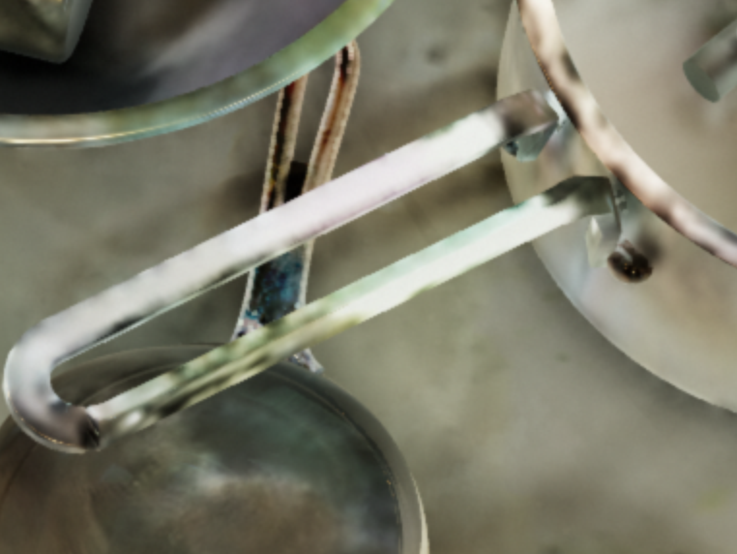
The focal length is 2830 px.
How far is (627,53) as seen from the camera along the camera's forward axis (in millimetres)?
696

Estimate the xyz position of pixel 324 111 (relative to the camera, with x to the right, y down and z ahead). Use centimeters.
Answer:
(-1.1, -4.0, 69.3)

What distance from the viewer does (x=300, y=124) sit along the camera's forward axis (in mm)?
691

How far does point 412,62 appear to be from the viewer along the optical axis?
699 millimetres

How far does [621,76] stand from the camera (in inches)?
27.30

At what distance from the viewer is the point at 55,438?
21.14 inches

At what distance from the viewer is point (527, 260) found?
68.2cm

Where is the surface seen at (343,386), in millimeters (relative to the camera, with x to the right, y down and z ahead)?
(-6, 26, 668)

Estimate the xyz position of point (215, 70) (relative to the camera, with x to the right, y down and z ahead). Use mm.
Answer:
(-36, -49, 678)

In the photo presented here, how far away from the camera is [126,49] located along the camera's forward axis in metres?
0.693

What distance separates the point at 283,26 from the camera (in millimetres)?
679

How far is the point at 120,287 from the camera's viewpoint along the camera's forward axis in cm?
55.2

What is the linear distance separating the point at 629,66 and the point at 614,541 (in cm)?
11.9
